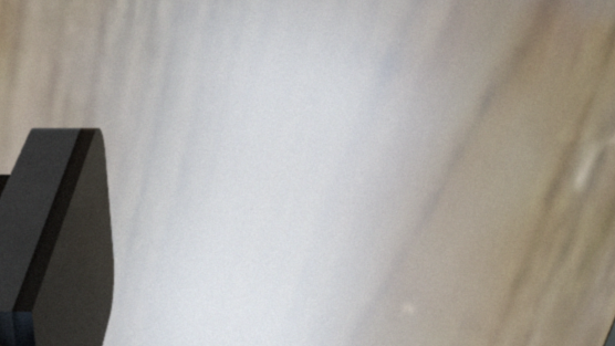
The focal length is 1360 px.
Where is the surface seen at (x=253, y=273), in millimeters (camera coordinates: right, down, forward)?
(-14, 26, 354)

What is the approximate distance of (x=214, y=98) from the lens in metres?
0.331

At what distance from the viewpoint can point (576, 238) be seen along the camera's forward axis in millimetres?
348

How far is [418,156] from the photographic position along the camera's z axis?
33.8 cm

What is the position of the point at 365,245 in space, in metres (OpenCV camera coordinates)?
(0.015, 0.019, 0.350)

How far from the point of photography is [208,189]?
34.2cm

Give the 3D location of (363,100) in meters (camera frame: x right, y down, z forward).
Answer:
(0.014, -0.018, 0.331)

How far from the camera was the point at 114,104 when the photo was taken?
33.2cm

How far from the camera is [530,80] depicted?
328 mm

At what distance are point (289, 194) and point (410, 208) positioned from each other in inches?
1.22

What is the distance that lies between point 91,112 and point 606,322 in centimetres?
14.5

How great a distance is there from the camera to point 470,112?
33.2 centimetres

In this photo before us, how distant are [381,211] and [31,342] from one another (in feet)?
0.783

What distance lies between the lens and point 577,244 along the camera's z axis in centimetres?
34.9

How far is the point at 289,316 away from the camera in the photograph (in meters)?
0.360
